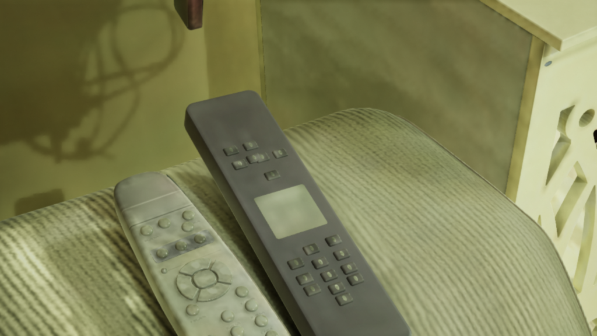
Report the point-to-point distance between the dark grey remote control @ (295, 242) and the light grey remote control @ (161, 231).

They're about 2.9 inches apart.

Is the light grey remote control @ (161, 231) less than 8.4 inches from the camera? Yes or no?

No

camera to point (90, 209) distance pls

The camera is 21.8 inches from point (90, 209).

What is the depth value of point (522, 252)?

Maybe 21.3 inches.

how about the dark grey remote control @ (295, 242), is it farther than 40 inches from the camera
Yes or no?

No

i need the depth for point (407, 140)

That's 24.3 inches.

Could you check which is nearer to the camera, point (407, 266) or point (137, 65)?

Point (407, 266).

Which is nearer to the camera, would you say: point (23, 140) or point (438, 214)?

The closer one is point (438, 214).

